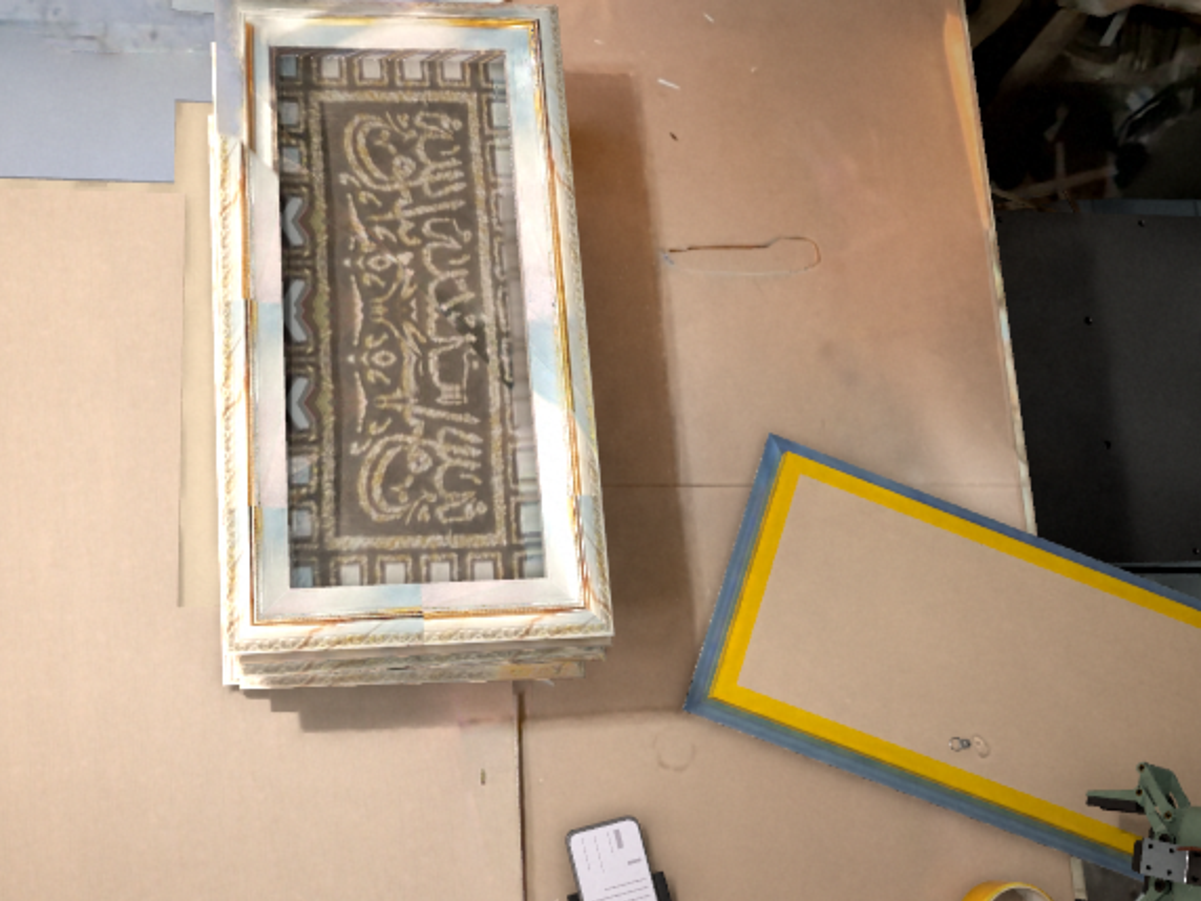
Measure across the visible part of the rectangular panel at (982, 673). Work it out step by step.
Physical span ≈ 28.0 cm
Endpoints: (933, 804), (1034, 535)
Span in the image = √((1034 − 933)² + (804 − 535)²) = 287 px
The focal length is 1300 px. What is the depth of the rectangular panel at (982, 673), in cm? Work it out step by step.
Distance = focal length × physical span ÷ span in the image = 1300 × 28.0 ÷ 287 = 126.8 cm
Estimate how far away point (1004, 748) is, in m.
1.19
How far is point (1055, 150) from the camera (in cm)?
223.0
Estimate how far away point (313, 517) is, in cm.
97.3
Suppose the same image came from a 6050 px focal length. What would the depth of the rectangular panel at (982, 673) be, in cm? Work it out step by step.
Distance = focal length × physical span ÷ span in the image = 6050 × 28.0 ÷ 287 = 590.2 cm
